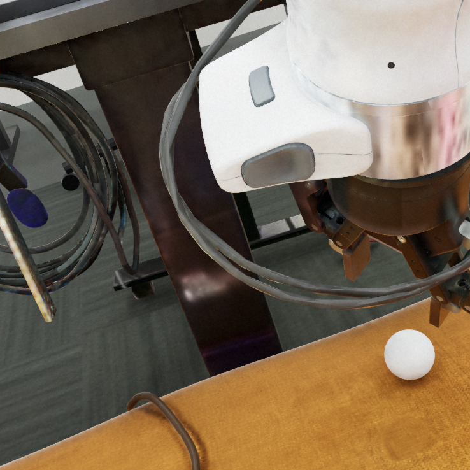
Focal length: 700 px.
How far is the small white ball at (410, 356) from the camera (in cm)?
50.8
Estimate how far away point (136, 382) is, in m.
1.35
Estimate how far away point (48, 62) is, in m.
0.56
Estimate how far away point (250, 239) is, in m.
1.57
